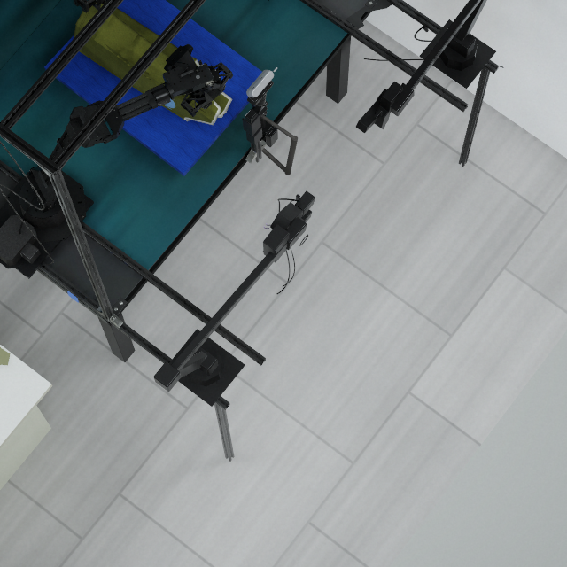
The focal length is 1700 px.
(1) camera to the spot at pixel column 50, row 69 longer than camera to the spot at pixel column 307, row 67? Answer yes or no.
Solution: No.
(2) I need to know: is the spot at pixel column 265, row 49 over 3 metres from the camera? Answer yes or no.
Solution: Yes.
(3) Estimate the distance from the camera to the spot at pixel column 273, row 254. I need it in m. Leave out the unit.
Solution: 4.29
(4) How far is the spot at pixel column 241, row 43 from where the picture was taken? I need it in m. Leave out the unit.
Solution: 4.70
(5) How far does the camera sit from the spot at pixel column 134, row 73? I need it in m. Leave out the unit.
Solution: 3.49
